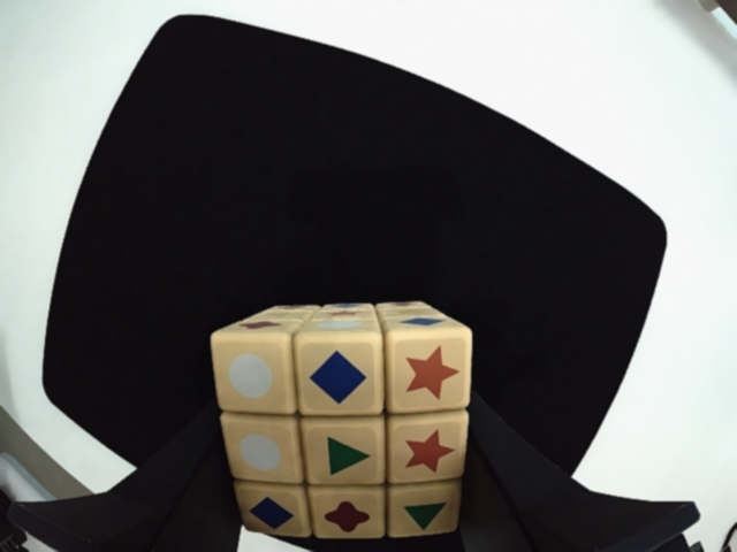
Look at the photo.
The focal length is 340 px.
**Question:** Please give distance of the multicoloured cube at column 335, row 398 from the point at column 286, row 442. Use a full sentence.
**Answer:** Measured point to point, the multicoloured cube at column 335, row 398 and the point at column 286, row 442 are 1.6 cm apart.

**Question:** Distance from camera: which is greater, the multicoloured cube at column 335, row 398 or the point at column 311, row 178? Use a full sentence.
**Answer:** Ranking the multicoloured cube at column 335, row 398 and the point at column 311, row 178 by depth, the farther comes out as the point at column 311, row 178.

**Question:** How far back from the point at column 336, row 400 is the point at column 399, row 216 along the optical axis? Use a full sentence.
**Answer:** Seen from the camera, the point at column 399, row 216 lies further off than the point at column 336, row 400 by about 9.0 cm.

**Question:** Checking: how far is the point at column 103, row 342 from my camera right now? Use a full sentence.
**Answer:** The point at column 103, row 342 sits 15.7 cm from the camera.

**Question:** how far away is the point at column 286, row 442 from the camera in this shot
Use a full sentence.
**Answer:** The depth at the point at column 286, row 442 is 6.8 cm.

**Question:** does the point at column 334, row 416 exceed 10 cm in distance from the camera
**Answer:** no

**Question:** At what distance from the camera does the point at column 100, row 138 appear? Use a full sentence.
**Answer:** The point at column 100, row 138 appears at a camera distance of 15.3 cm.

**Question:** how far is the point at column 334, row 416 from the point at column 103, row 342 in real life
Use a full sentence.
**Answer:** Measured point to point, the point at column 103, row 342 and the point at column 334, row 416 are 17.6 cm apart.

